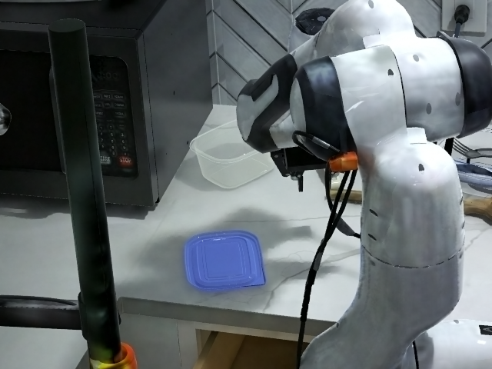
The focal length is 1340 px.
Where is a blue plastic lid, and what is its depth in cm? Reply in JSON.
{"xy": [228, 270], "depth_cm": 204.8}
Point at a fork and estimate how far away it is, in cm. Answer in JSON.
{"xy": [471, 155], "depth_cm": 226.4}
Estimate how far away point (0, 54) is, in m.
2.111
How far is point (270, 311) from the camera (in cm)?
196.4
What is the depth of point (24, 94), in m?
2.138
